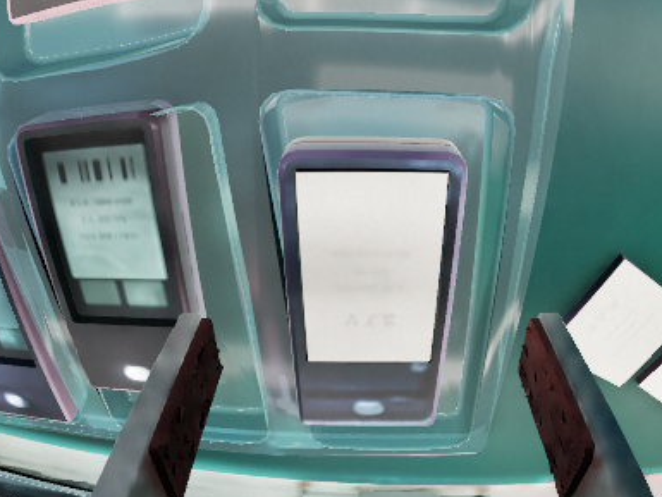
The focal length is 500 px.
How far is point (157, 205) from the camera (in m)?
0.137
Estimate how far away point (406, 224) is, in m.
0.141
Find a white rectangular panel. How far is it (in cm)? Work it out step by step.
Pixel: (386, 300)
Opposite edges: (301, 264), (439, 264)
Size in pixels = 439 - 301 = 138 px
Physical size ≈ 4.1 cm
Distance = focal length × physical size / size in pixels = 500 × 4.1 / 138 = 14.9 cm
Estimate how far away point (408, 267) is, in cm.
14.9
